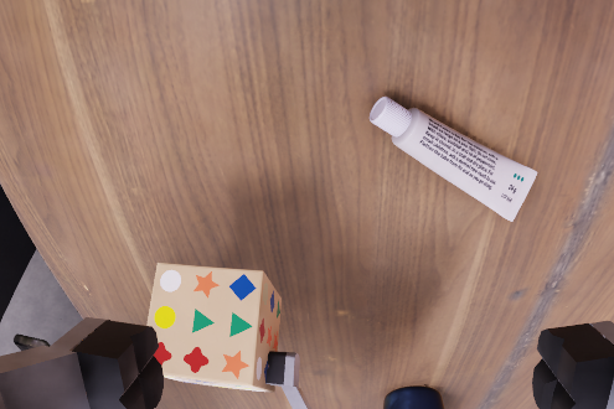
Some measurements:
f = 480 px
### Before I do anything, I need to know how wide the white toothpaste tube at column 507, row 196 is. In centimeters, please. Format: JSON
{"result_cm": 2.8}

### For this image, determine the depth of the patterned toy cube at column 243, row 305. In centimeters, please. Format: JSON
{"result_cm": 21.2}

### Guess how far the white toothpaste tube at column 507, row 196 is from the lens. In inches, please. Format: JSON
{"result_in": 11.9}

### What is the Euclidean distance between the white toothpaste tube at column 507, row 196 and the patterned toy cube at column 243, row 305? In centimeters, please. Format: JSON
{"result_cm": 17.8}

